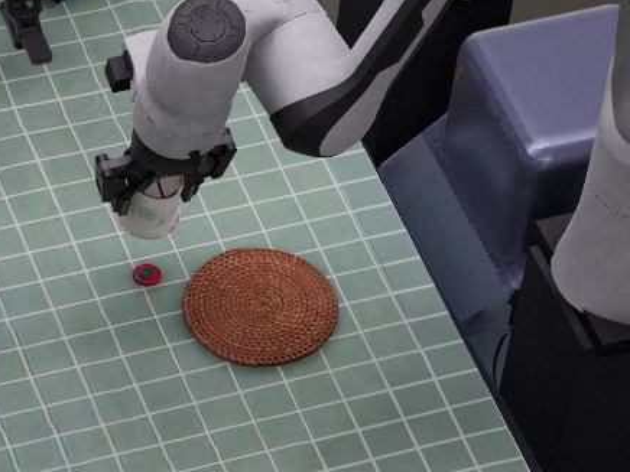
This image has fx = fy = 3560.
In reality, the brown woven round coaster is 0.16 m wide.
